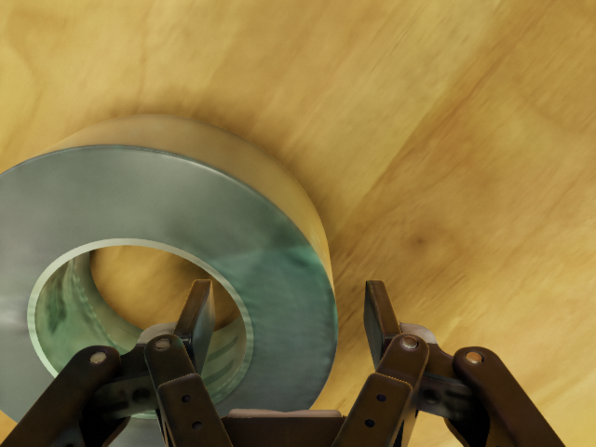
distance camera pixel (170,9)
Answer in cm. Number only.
16.0

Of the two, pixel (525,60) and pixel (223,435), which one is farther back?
pixel (525,60)

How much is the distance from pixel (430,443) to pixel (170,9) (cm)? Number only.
24.8

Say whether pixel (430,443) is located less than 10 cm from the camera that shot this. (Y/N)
N.

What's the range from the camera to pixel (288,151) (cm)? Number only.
18.2

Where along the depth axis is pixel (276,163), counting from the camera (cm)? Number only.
17.7

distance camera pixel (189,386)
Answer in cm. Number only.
12.0

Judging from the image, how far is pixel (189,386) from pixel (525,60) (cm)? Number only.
16.1

